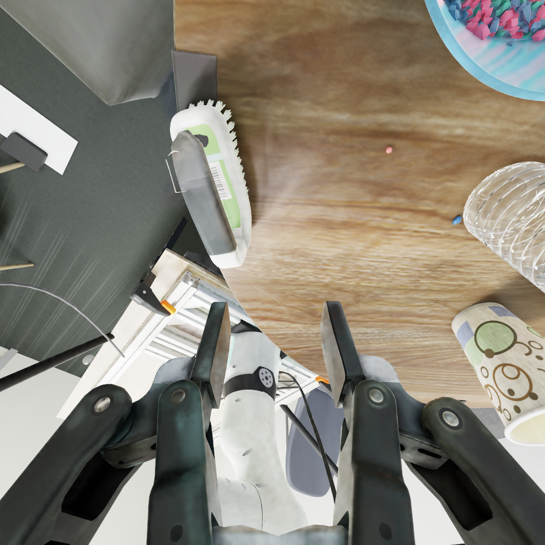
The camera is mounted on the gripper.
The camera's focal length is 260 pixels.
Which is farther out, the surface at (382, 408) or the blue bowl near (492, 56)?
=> The blue bowl near (492, 56)
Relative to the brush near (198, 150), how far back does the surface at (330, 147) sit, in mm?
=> About 56 millimeters
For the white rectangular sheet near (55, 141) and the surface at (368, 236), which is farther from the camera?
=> The white rectangular sheet near (55, 141)
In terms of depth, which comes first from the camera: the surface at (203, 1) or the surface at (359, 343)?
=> The surface at (203, 1)
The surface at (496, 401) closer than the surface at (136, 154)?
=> Yes
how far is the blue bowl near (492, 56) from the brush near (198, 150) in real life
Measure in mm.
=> About 151 millimeters
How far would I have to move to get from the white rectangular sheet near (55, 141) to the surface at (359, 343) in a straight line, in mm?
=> About 1482 millimeters
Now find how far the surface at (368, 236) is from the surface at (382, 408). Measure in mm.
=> About 186 millimeters
